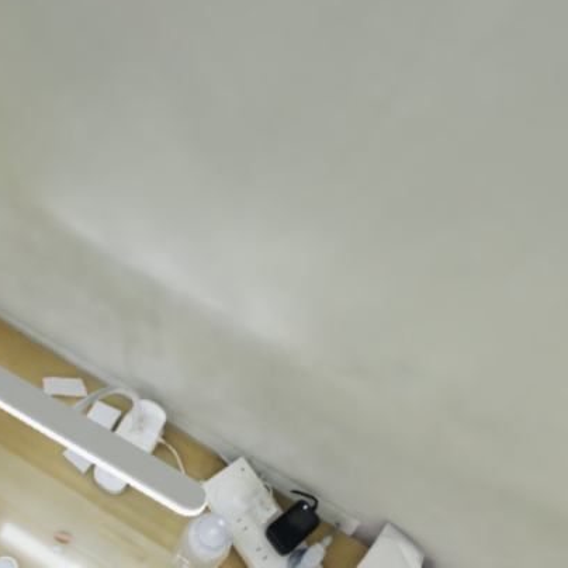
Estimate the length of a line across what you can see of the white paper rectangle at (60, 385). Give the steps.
True span ≈ 5.5 cm
Edges: (43, 385), (84, 387)
Span in pixels = √((84 − 43)² + (387 − 385)²) = 41 px
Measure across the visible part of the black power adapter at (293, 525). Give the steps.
True span ≈ 7.9 cm
Edges: (271, 545), (317, 506)
Span in pixels = √((317 − 271)² + (545 − 506)²) = 60 px
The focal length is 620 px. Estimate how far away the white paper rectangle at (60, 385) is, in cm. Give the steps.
Distance = focal length × true span / span in pixels = 620 × 5.5 / 41 = 83.2 cm
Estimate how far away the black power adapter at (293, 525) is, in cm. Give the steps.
Distance = focal length × true span / span in pixels = 620 × 7.9 / 60 = 81.6 cm
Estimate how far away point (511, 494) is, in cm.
61.1
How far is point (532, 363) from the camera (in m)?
0.474
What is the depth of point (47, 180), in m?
0.604
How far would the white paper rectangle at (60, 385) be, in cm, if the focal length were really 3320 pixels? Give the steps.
Distance = focal length × true span / span in pixels = 3320 × 5.5 / 41 = 445.4 cm
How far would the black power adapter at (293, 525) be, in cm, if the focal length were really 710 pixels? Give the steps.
Distance = focal length × true span / span in pixels = 710 × 7.9 / 60 = 93.5 cm
